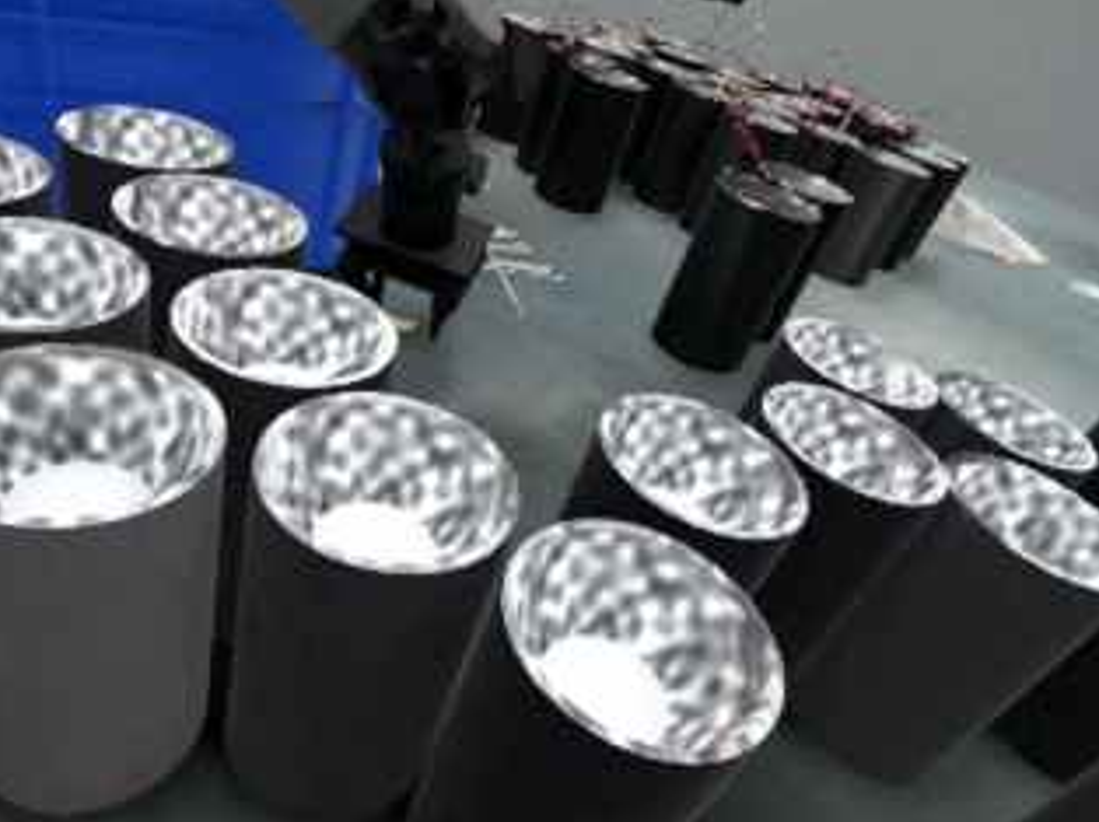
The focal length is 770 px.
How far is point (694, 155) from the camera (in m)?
1.02
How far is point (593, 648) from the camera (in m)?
0.27
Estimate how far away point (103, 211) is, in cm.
40.3
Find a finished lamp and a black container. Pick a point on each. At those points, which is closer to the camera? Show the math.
Finished lamp: pixel (57, 554), depth ≈ 21.0 cm
Black container: pixel (719, 267), depth ≈ 67.0 cm
Comparison: 21.0 < 67.0
Closer to the camera: finished lamp
